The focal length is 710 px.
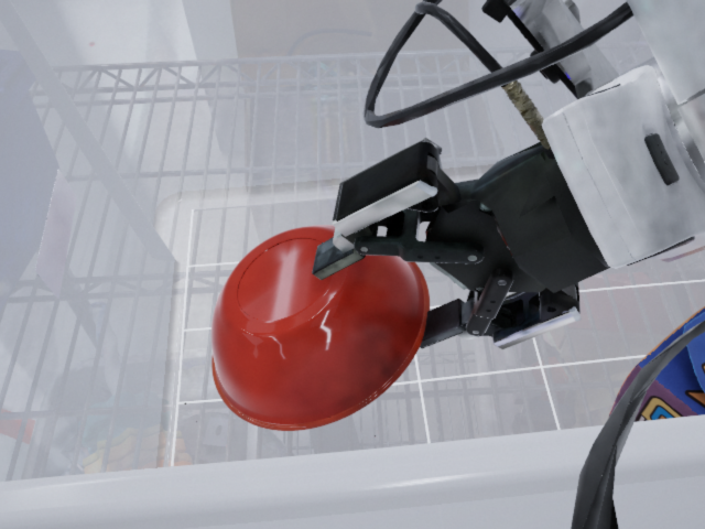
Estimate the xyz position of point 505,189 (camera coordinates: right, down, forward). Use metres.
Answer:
(0.072, -0.036, 0.333)

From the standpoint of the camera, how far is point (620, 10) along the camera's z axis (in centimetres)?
22.2

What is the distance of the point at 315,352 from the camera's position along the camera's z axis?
41.6cm

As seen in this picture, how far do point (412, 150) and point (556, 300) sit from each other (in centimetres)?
12.3

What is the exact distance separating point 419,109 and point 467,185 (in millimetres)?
93

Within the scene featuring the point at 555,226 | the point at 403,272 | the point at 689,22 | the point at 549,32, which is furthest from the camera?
the point at 403,272

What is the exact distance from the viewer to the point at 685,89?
20.5cm

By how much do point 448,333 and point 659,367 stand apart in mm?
280

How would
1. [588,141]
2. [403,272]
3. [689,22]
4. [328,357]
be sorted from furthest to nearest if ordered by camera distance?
[403,272]
[328,357]
[588,141]
[689,22]

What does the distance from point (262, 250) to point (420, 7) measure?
0.210 m

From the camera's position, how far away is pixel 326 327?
41.7 centimetres

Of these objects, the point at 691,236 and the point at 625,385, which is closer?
the point at 691,236

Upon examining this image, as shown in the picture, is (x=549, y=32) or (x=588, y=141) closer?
(x=588, y=141)

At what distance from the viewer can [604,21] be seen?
0.731 feet

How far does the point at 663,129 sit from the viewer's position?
0.890 ft

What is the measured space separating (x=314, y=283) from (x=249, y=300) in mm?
44

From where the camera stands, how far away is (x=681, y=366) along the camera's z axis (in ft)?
1.293

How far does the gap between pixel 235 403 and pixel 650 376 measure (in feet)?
1.157

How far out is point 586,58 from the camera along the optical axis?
13.46 inches

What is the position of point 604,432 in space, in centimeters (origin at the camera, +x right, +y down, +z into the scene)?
(4.1, 2.7, 11.4)

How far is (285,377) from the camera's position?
0.421m

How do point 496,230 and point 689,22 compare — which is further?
point 496,230

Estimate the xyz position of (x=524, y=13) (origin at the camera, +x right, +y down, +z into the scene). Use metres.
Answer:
(0.083, -0.120, 0.337)
